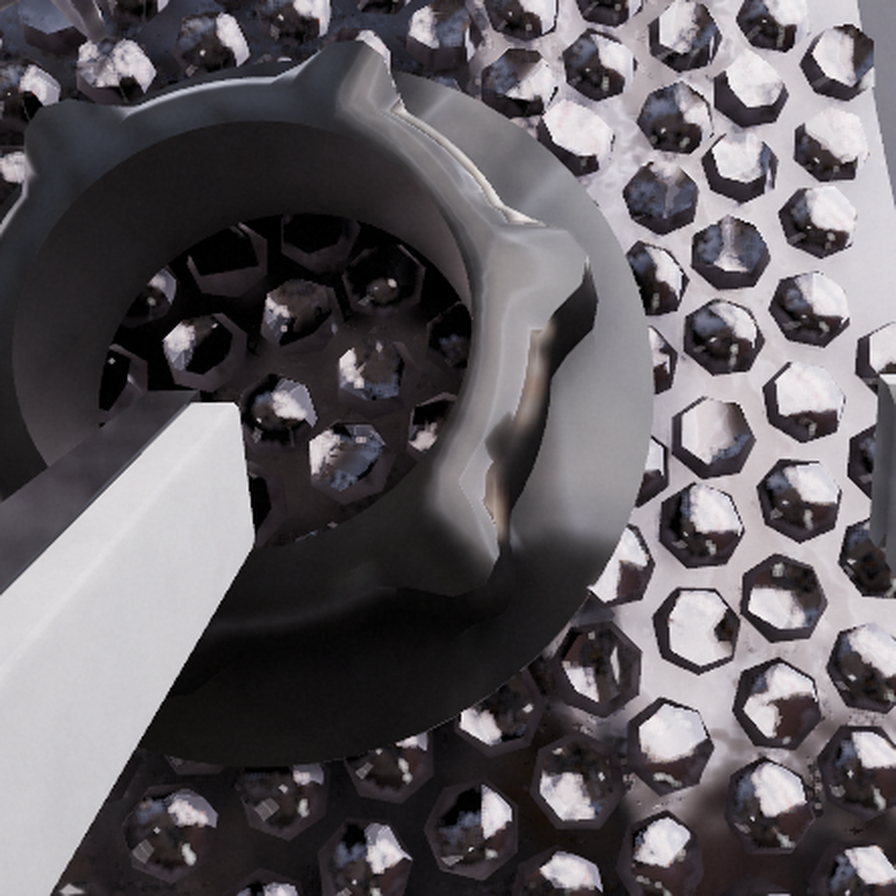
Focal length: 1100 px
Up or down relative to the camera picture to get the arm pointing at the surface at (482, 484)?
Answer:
In the gripper's camera frame, the direction toward the surface at (482, 484) is down.
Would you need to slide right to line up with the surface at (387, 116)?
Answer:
No.
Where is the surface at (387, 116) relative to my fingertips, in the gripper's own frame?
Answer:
In the end effector's own frame, reaching the surface at (387, 116) takes a move of 0.018 m to the left, 0.021 m up and 0.048 m forward.
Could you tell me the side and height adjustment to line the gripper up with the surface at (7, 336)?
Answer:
Centering the claw on the surface at (7, 336) means moving it 0.055 m to the left and 0.000 m up.
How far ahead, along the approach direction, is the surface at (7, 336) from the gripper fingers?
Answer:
Depth-wise, along the approach, the surface at (7, 336) lies in front of the fingers by 0.034 m.
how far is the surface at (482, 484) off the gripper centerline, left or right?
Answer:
The arm's lateral step to align the jaws with the surface at (482, 484) is 0.007 m to the left.
